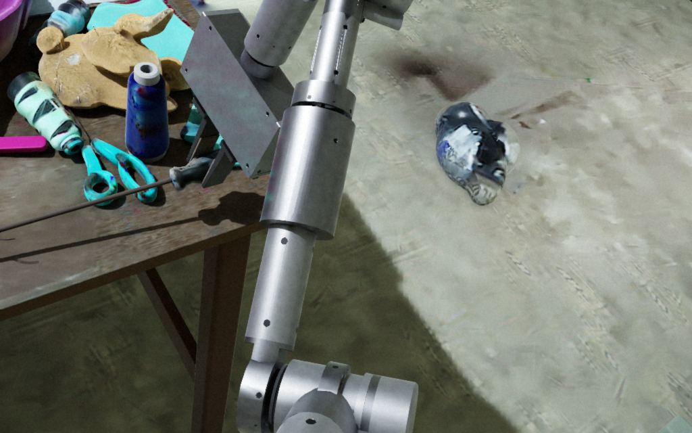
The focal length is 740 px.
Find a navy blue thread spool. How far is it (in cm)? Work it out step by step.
Position in the image: (150, 82)
Opposite edges: (126, 112), (167, 112)
Span in pixels = 167 - 126 = 41 px
Actual span ~ 4.6 cm
Distance = focal length * actual span / span in pixels = 740 * 4.6 / 41 = 83.0 cm
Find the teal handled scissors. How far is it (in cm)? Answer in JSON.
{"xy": [122, 156], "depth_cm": 86.8}
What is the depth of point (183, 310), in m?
1.70
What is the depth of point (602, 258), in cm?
206.6
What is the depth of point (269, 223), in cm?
57.0
